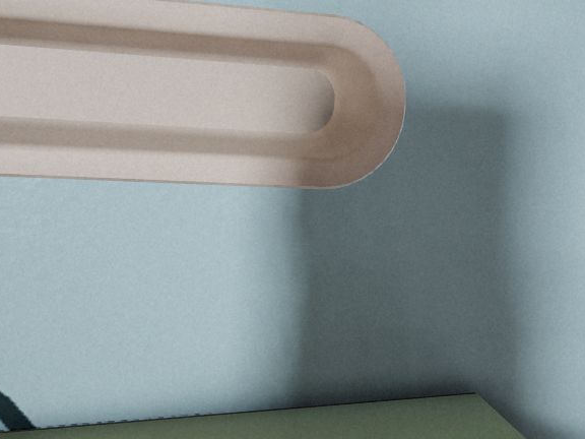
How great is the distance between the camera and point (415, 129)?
104mm

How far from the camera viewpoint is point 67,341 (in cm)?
9.9

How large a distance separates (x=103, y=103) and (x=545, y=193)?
0.222 feet

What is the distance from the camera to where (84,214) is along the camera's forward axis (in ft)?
0.318

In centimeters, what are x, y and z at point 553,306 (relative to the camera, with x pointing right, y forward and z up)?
(4.1, 11.4, -1.4)

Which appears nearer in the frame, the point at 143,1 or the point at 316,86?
the point at 143,1

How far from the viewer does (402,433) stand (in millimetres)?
99

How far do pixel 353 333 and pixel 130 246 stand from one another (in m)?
0.035

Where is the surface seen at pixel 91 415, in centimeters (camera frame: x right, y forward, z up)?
(-2.8, 10.2, -2.7)

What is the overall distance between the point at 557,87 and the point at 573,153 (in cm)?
1.0

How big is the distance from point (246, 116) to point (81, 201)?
29 mm

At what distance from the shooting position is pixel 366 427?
3.98 inches

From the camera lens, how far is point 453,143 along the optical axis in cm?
10.6

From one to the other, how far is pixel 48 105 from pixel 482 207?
6.6cm

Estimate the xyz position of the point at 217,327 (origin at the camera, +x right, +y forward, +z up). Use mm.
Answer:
(-11, 103, -15)

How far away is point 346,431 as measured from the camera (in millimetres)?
100

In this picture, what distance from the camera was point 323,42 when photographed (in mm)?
99

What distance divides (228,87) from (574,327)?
0.066m

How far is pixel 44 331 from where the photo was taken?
0.099 m
